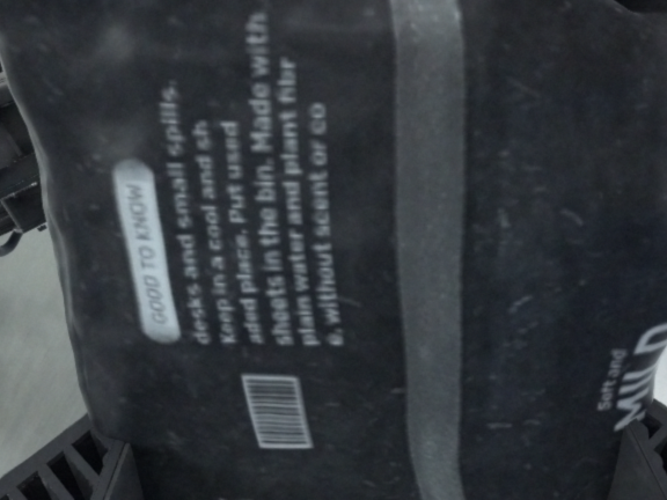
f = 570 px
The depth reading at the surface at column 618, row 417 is 3.0in.
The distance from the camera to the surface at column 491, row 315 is 2.6in.
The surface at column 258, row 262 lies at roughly 2.5in from the camera.
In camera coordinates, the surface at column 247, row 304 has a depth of 2.6in.
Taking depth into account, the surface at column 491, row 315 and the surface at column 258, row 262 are 1.1in apart.
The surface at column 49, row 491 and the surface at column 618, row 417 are 2.9in apart.
